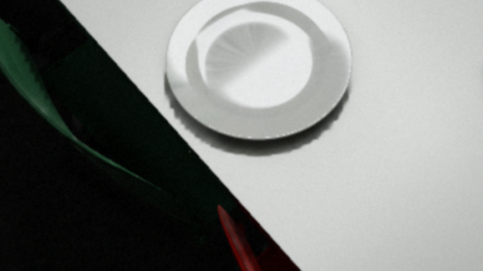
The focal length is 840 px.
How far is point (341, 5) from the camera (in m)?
1.243
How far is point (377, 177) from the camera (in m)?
1.104
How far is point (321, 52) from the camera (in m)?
1.191
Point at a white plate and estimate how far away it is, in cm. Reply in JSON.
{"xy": [276, 77], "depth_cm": 118.2}
